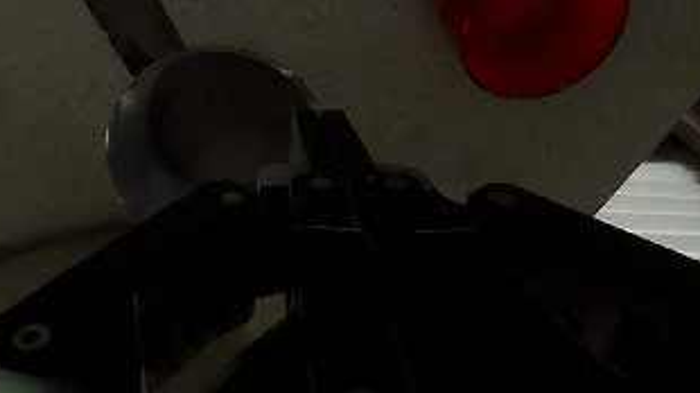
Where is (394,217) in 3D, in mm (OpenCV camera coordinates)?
(6, 3, 122)

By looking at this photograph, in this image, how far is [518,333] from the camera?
94mm

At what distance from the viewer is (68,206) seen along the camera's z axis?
0.965 ft

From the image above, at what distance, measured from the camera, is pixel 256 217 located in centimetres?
11.8

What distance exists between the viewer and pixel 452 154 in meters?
0.353

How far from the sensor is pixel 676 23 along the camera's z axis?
13.00 inches

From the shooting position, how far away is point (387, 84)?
30.1 cm

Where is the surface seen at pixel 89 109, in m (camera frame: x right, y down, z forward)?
(-0.117, -0.038, 0.254)

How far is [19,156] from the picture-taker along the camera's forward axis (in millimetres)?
260

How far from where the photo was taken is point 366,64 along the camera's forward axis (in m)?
0.287
